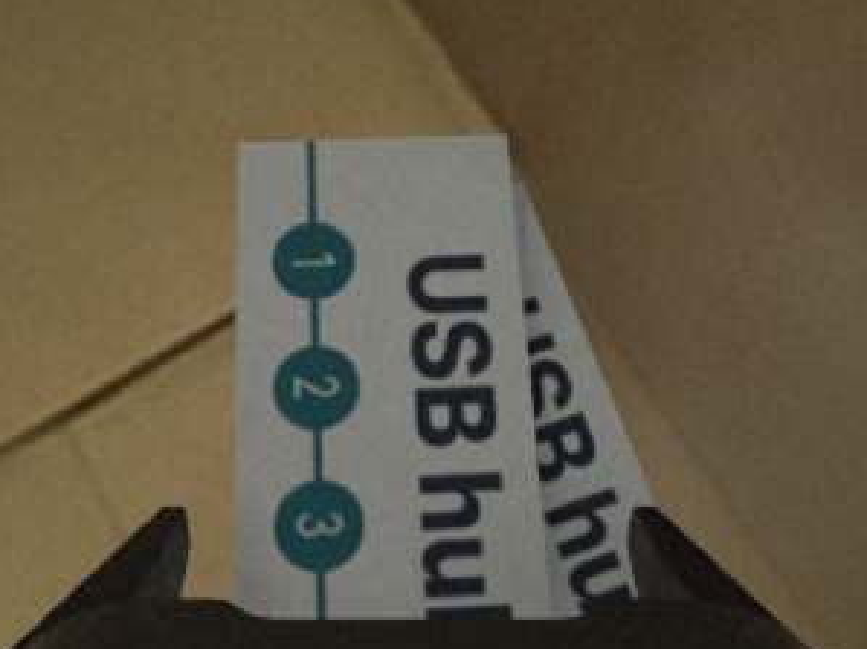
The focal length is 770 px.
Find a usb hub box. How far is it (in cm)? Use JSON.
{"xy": [395, 233], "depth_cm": 18.7}
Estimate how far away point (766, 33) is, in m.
0.117
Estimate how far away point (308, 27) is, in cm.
26.3
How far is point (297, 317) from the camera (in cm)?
18.1
